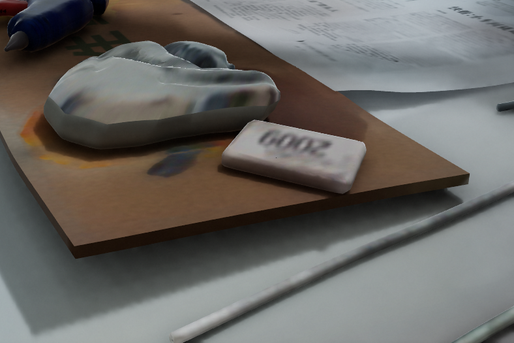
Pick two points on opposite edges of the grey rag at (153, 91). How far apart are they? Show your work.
True size ≈ 11.5 cm
Endpoints: (43, 108), (266, 74)
Apparent size = sqrt((266 - 43)^2 + (108 - 74)^2) = 226 px
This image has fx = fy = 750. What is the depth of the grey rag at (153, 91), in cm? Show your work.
Distance from the camera = focal length * true size / apparent size = 750 * 11.5 / 226 = 38.2 cm
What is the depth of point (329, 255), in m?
0.301
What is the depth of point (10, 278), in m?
0.292
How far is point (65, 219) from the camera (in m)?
0.286
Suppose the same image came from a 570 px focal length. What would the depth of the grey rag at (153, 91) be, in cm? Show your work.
Distance from the camera = focal length * true size / apparent size = 570 * 11.5 / 226 = 29.0 cm
